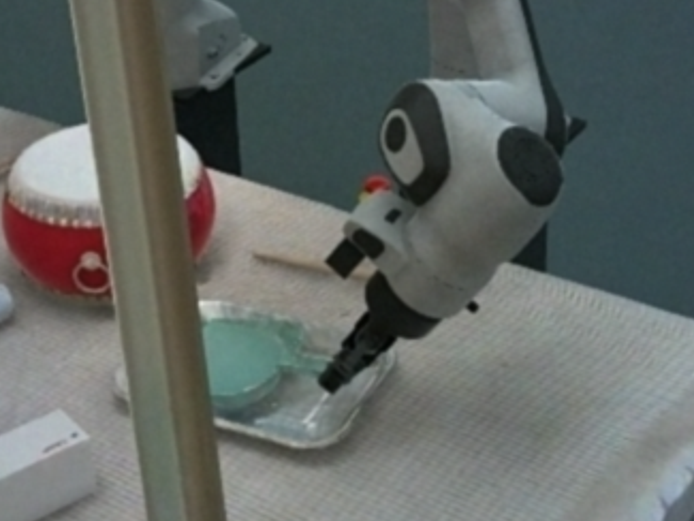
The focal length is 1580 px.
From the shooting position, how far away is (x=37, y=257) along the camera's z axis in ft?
5.53

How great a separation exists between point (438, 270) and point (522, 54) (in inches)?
8.77

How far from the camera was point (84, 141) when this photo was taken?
5.825 feet

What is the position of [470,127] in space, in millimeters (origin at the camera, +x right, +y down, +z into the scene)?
(104, -112, 1330)

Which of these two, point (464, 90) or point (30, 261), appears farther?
point (30, 261)

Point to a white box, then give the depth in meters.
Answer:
[1,477], 1.381 meters

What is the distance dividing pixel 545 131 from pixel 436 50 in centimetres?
50.2

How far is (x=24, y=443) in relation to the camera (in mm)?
1421

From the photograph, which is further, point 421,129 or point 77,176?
point 77,176

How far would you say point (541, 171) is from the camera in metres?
1.31

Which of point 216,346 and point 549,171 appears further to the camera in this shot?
point 216,346

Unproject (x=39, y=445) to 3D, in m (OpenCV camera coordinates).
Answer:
(-0.277, 0.167, 1.418)

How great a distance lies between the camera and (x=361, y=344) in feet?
4.73

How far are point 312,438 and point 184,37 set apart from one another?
0.81 metres

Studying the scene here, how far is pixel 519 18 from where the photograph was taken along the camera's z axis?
1.43 m

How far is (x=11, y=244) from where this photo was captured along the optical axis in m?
1.72

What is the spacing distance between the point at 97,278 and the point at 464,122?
1.708 feet

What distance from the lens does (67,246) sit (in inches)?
65.51
